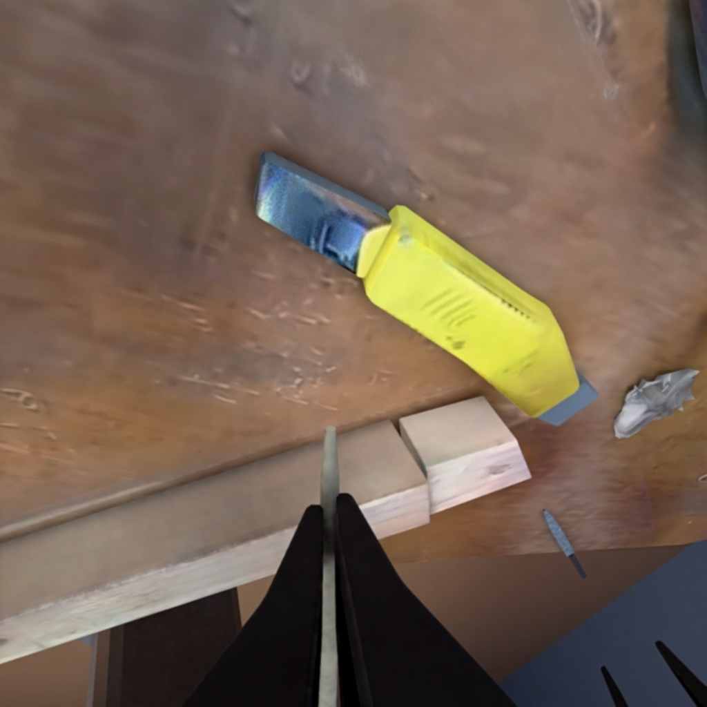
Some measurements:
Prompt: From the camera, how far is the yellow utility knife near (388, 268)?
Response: 15.2 centimeters

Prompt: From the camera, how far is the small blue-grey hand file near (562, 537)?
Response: 34.6 centimeters

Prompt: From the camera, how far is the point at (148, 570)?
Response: 17.8 centimeters

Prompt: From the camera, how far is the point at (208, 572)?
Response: 18.9 centimeters

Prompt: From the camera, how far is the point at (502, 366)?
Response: 19.6 centimeters

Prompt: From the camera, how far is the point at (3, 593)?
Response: 17.9 centimeters

